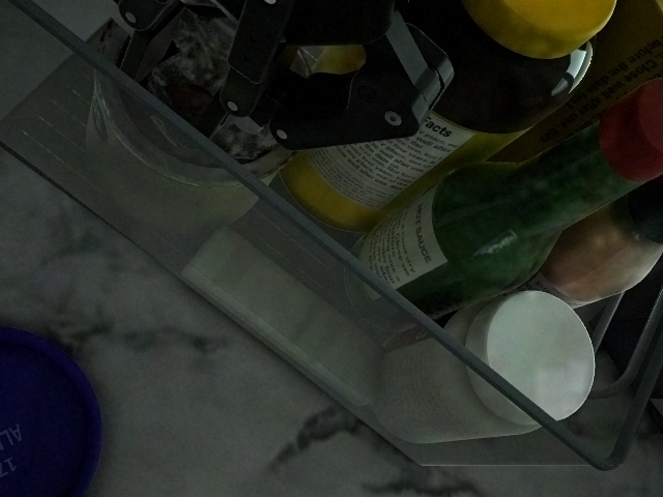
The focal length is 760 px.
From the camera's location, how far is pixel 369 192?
0.319m

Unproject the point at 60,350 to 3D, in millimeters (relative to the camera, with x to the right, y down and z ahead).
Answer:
(-108, 41, 304)

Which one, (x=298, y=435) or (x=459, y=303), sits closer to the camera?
(x=459, y=303)

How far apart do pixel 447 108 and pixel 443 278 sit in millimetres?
68

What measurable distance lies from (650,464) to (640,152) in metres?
0.254

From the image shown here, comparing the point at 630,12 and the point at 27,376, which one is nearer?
the point at 630,12

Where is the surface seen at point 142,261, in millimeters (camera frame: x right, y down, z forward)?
(-83, 6, 333)

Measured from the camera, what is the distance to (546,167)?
9.45 inches

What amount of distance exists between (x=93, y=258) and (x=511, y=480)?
22.2 centimetres

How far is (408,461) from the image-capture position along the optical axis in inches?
13.86

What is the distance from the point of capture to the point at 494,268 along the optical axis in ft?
0.894

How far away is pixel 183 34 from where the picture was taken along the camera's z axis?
1.001 ft

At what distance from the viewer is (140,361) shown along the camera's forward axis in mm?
321

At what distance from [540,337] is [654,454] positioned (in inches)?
7.08

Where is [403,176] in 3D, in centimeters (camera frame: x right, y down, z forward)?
(2.8, -2.8, 30.0)

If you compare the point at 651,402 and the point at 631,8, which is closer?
the point at 631,8

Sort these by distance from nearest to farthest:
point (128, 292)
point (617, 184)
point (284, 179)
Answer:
1. point (617, 184)
2. point (128, 292)
3. point (284, 179)

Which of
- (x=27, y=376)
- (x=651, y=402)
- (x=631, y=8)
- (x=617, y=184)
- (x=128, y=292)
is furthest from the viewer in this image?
(x=651, y=402)

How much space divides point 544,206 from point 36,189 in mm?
211

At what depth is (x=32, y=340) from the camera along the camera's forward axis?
11.86 inches

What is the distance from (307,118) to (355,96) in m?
0.026

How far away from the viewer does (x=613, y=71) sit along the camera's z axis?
28.9 centimetres

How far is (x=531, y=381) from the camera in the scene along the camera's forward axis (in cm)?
26.6
